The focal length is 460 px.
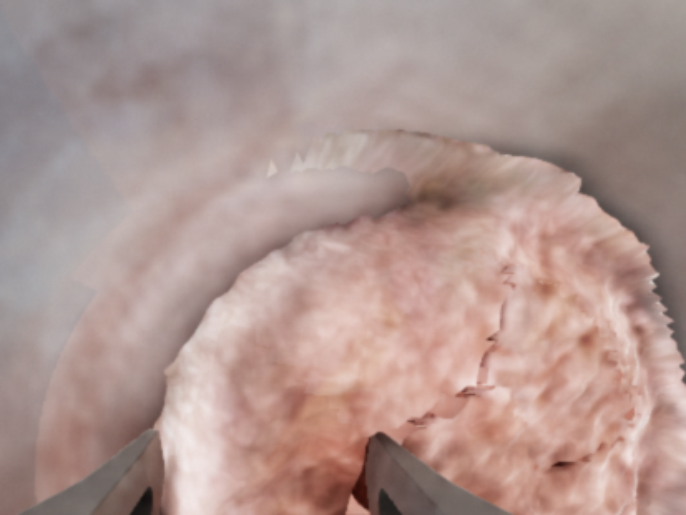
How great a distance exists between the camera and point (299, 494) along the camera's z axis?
0.102 m

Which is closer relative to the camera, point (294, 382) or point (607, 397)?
point (294, 382)

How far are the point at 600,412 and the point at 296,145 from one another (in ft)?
0.375

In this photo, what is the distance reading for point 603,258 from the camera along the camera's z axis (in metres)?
0.124

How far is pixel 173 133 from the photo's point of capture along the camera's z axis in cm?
7.7

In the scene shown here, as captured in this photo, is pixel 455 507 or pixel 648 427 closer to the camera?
pixel 455 507

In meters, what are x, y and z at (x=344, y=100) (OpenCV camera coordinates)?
(0.001, -0.034, 0.096)

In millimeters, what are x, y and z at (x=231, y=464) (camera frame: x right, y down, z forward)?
(-25, 47, 94)

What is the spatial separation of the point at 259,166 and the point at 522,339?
81 millimetres

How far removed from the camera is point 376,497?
0.099m

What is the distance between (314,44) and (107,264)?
0.071 meters

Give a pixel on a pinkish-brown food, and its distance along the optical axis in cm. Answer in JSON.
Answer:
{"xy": [449, 195], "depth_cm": 13.6}

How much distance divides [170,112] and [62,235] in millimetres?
30

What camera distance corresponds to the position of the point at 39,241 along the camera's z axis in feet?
0.217

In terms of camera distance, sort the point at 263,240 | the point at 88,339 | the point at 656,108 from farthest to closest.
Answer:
1. the point at 263,240
2. the point at 88,339
3. the point at 656,108

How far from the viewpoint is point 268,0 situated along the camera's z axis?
0.055 meters

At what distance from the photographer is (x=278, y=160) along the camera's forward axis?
11.5 centimetres

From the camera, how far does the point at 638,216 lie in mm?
113
